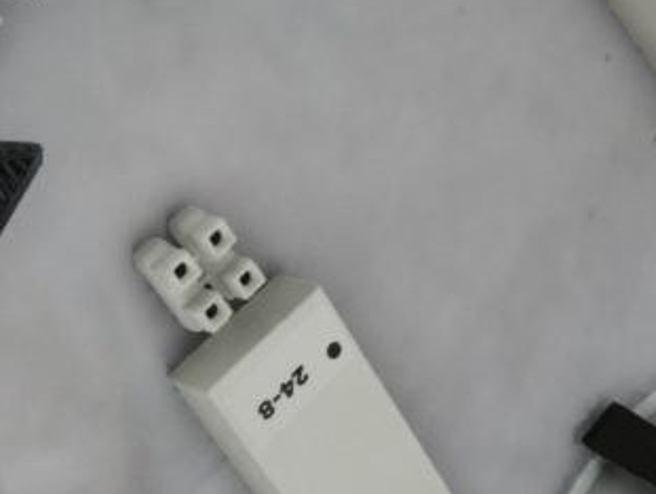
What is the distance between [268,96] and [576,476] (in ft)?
0.499

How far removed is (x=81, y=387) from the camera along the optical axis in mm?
264

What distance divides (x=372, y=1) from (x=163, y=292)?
88mm

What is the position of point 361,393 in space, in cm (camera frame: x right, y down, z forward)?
(0.8, 3.4, 28.3)

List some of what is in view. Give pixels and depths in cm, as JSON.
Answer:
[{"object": "led driver", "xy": [311, 372], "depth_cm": 27.4}]

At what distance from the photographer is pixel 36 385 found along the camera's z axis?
25.8cm

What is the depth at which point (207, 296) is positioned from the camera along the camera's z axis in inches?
10.35

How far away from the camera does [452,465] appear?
328 millimetres

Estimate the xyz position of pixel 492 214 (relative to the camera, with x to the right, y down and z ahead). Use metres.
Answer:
(0.044, -0.009, 0.325)

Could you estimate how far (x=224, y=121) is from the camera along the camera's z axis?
275mm

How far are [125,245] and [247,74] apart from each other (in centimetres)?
4.7

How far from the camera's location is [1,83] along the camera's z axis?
24.6 cm

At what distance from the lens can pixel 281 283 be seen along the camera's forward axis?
0.282 metres

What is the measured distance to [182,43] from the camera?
0.874ft
